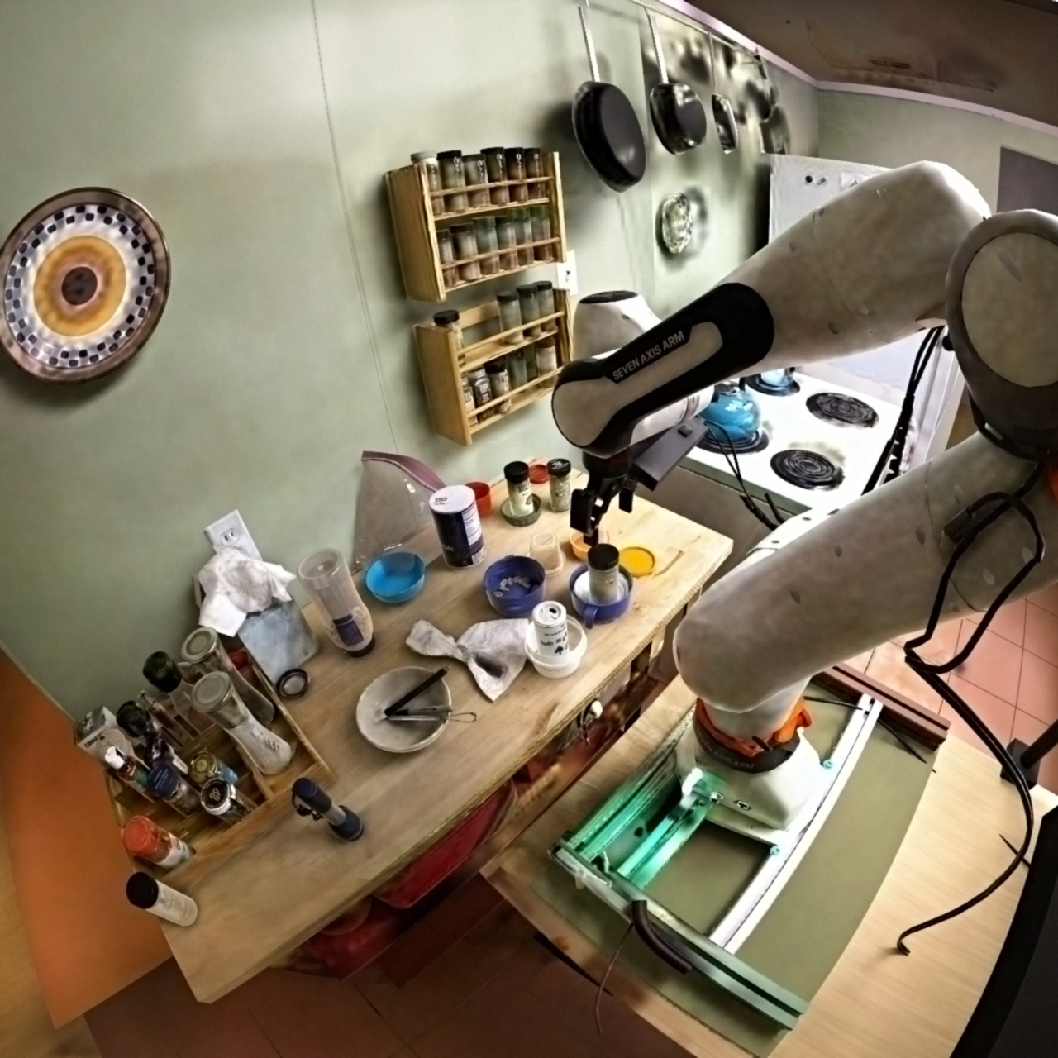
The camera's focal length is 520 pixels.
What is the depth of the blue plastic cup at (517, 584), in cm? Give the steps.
Physical span ≈ 10.6 cm
Opposite edges: (483, 584), (544, 584)
Span in pixels = 544 - 483 = 61 px
Depth = focal length · physical span / span in pixels = 520 · 10.6 / 61 = 90.4 cm
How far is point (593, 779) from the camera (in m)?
0.676
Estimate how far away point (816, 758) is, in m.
0.545
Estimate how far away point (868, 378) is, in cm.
156.5
